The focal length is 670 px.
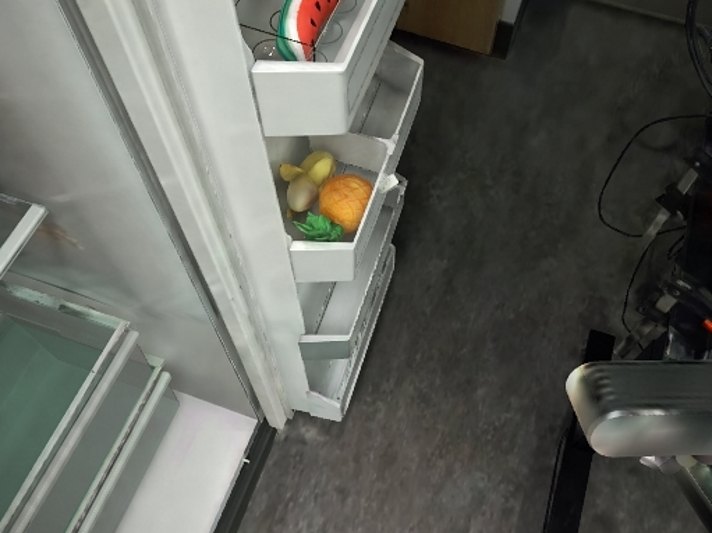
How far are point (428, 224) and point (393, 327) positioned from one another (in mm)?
370

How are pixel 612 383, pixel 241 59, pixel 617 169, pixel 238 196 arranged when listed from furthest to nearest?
pixel 617 169, pixel 238 196, pixel 241 59, pixel 612 383

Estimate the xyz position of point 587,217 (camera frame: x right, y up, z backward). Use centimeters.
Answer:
(73.6, 15.5, -210.0)

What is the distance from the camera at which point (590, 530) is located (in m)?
1.648

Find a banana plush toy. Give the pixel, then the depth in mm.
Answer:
(304, 187), 1019 mm

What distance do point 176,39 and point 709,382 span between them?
0.528 m

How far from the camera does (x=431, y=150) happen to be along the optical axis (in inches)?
87.72

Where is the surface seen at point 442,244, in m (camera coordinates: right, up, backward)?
(0.266, 0.069, -2.052)

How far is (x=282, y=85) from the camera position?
25.78 inches

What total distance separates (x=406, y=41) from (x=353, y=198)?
1.683 m

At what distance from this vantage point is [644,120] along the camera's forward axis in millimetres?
2298

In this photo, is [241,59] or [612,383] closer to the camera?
[612,383]

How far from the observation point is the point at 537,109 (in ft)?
7.611

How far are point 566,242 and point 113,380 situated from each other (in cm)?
141.0

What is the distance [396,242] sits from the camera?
80.87 inches

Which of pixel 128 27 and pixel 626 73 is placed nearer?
pixel 128 27

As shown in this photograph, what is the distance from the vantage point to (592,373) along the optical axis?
1.032 ft

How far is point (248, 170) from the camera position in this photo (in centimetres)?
77.9
